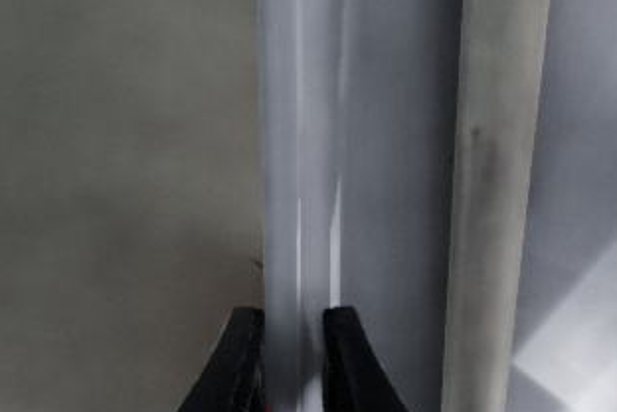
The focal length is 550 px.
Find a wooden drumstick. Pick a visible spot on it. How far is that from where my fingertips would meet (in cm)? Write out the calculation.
Where the fingertips would meet: pixel (293, 345), depth ≈ 12.0 cm
Wooden drumstick: pixel (517, 50), depth ≈ 9.5 cm
Forward = object depth − fingertip depth = 9.5 − 12.0 = -2.5 cm
Right of the fingertips ≈ 3.9 cm
Down from the fingertips ≈ -5.4 cm
Distance = √(forward² + right² + down²) = √((-2.5)² + 3.9² + (-5.4)²) = 7.1 cm
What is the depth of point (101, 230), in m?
0.229
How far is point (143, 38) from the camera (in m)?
0.203
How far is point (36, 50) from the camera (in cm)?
19.6
